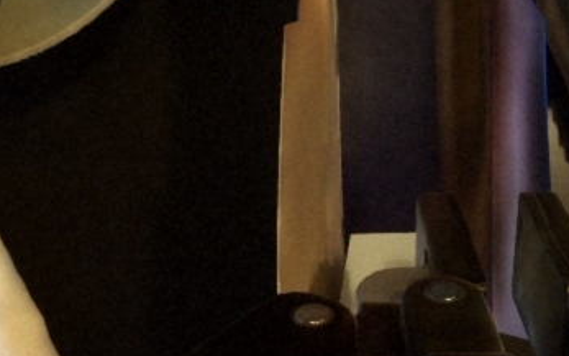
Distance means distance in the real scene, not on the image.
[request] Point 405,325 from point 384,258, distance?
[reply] approximately 10.3 cm
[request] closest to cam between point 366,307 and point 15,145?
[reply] point 366,307
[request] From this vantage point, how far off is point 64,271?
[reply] approximately 37.1 cm
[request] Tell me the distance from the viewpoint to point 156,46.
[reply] approximately 37.3 cm
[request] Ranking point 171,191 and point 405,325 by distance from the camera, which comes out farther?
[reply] point 171,191
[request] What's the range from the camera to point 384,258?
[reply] approximately 22.6 cm
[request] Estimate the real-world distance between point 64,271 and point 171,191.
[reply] approximately 5.1 cm
